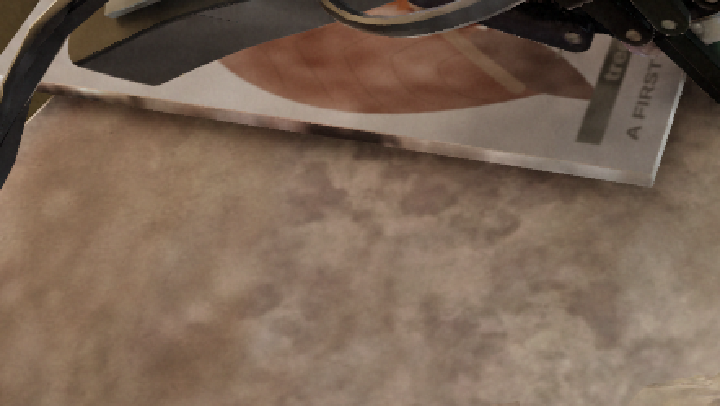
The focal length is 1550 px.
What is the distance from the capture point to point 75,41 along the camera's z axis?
0.374m

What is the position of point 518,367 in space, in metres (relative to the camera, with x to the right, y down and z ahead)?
(0.043, 0.045, 0.421)

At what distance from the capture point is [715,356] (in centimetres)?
41.2

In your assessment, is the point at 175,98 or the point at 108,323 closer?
the point at 108,323

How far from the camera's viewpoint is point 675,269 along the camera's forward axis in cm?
43.4

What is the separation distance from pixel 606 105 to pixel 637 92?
1.1 cm

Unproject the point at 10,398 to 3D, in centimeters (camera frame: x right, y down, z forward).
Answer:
(-9.7, 5.5, 44.5)

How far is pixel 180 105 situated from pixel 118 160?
0.026 meters

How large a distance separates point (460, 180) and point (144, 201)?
99 millimetres

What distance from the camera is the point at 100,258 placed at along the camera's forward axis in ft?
1.558

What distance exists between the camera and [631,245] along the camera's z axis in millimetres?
443

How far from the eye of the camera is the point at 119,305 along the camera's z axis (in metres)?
0.461

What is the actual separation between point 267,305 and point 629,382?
0.108 m

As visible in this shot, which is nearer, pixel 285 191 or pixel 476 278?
pixel 476 278

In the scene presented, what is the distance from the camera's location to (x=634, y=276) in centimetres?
43.5

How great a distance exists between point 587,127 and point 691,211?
0.140 ft

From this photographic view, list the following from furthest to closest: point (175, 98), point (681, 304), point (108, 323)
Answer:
point (175, 98), point (108, 323), point (681, 304)

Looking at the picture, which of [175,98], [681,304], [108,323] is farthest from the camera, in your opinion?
[175,98]

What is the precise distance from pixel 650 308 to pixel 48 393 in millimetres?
170

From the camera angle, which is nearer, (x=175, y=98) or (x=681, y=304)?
(x=681, y=304)

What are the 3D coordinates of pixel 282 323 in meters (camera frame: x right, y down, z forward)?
(-0.022, 0.034, 0.446)

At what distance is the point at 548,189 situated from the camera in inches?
18.20

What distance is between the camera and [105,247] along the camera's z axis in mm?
478
